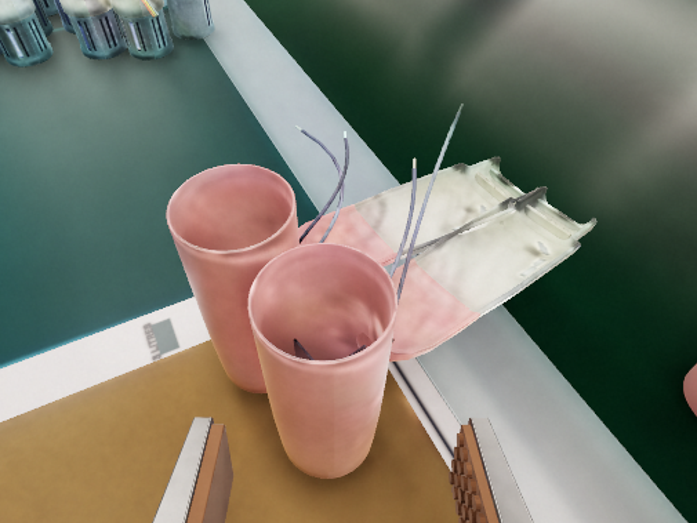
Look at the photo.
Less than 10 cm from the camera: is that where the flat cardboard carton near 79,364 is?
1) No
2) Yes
1)
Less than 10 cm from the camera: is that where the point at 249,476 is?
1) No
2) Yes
1)
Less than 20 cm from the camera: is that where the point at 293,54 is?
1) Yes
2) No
2)
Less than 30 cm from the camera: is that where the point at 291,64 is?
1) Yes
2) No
2)
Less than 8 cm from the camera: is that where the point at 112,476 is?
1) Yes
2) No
2)
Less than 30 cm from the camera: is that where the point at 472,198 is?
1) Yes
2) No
1)
